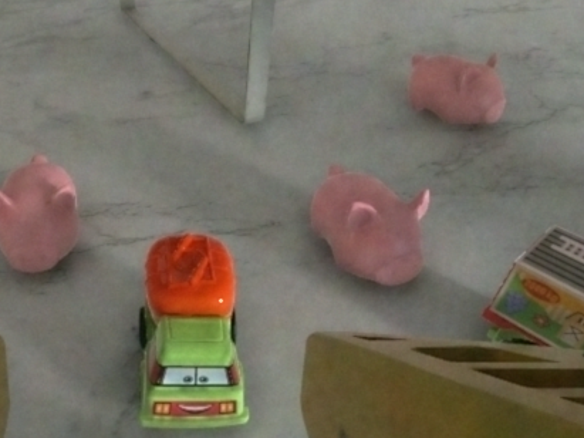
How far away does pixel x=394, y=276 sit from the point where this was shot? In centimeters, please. ~20.3 cm
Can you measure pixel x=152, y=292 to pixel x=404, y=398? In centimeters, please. ~10.1 cm
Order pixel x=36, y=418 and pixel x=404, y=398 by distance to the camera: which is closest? pixel x=404, y=398
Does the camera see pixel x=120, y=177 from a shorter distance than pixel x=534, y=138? yep
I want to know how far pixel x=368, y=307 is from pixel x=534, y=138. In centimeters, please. ~15.7 cm
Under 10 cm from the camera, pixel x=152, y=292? nope
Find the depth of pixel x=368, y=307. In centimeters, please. ~19.9 cm
